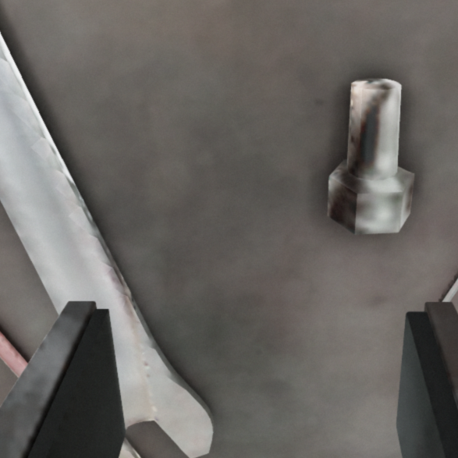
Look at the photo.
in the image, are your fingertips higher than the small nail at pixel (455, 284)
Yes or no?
no
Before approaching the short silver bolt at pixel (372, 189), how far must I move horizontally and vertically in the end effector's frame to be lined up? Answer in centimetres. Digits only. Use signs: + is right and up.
2.0, 1.7
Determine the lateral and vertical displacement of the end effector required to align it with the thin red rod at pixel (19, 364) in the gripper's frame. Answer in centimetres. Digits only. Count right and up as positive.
-6.1, -3.6
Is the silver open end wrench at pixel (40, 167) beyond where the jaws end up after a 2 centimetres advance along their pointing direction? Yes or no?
yes
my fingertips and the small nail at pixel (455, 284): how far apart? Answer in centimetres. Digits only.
6.1
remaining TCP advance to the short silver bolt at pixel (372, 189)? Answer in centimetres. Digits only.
3.1
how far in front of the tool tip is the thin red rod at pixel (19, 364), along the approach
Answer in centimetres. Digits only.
4.7
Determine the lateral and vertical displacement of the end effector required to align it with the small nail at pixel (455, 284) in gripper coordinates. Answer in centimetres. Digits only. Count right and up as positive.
4.1, -1.2
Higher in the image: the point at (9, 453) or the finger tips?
the finger tips
